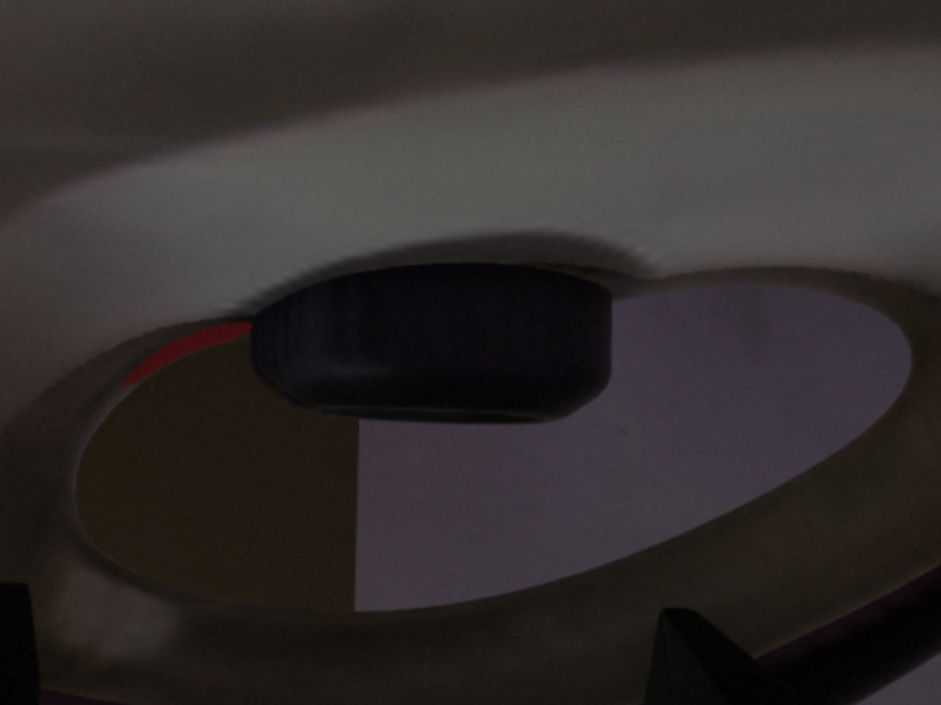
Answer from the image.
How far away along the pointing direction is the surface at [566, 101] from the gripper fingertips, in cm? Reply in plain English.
Something like 4.3 cm.
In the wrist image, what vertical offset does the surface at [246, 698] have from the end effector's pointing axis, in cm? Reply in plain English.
Shift 3.9 cm down to line up.
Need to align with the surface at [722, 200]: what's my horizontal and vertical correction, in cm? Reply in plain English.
Jog 4.5 cm to the right and 2.4 cm up.
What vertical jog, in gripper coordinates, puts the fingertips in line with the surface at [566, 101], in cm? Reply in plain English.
For the arm to point straight at the surface at [566, 101], its up/down shift in the tool frame is 3.9 cm up.
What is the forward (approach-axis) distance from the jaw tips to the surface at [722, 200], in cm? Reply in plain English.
Around 5.3 cm to go.
